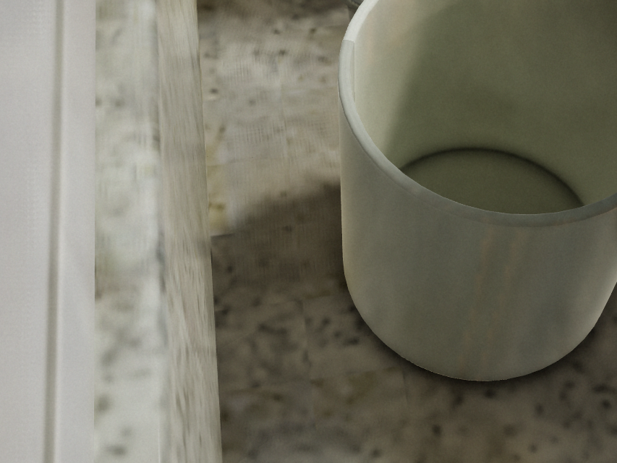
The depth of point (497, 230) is 0.218 m.
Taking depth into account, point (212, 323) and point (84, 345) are 0.107 m apart.
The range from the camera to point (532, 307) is 0.252 m.
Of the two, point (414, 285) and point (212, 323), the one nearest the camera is point (414, 285).
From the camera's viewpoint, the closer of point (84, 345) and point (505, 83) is point (84, 345).
